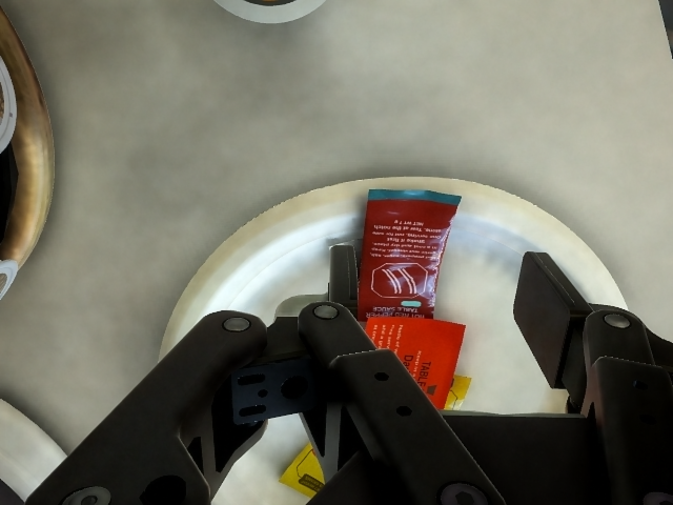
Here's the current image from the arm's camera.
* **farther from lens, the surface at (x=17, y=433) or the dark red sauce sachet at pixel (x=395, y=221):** the surface at (x=17, y=433)
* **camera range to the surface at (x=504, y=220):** 9.3 inches
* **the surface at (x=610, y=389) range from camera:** 3.8 inches
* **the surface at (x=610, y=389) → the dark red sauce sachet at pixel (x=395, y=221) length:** 5.5 inches
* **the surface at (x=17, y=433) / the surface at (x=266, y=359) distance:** 9.1 inches
